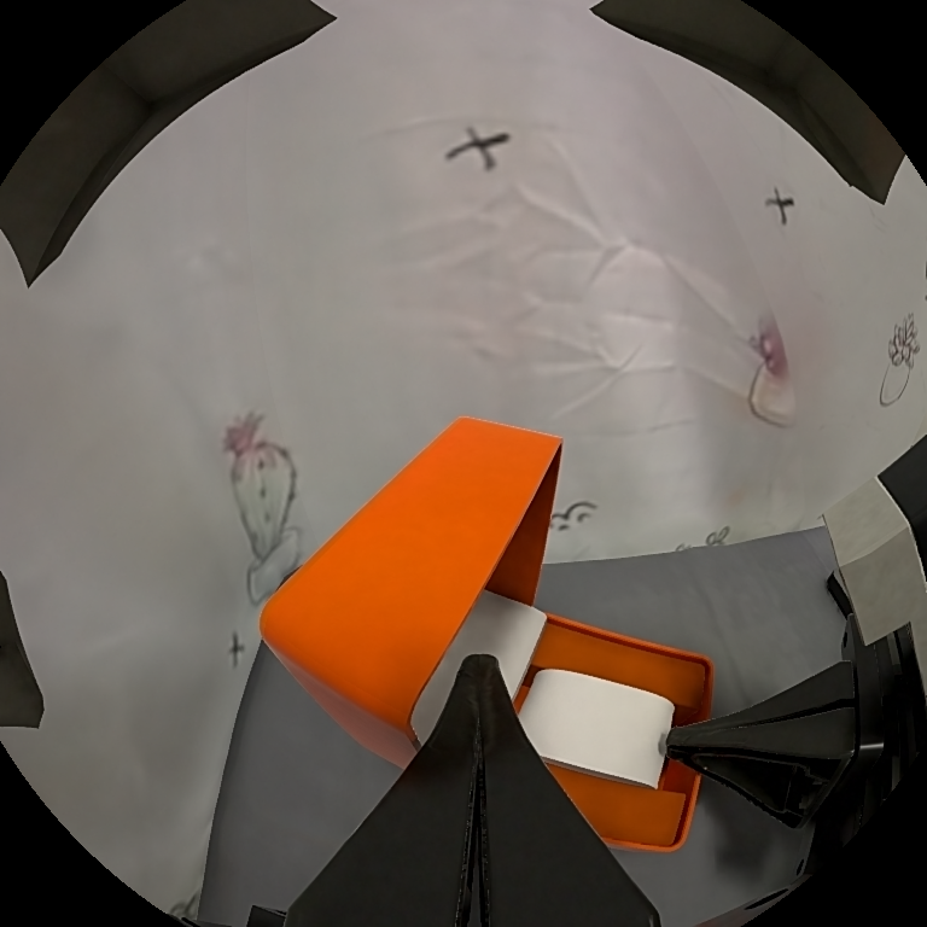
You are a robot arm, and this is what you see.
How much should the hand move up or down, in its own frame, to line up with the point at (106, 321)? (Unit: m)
It's 0.099 meters up in the gripper's frame.
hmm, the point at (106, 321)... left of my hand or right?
Left.
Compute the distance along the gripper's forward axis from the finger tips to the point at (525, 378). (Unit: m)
0.110 meters more.
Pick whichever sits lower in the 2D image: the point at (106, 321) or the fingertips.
The fingertips are lower in the 2D image.
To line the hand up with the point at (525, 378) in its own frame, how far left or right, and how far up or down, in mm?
Shift 20 millimeters right and 58 millimeters up.
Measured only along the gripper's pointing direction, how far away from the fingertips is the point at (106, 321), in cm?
Approximately 2.1 centimeters.
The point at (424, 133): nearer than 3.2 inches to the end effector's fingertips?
no
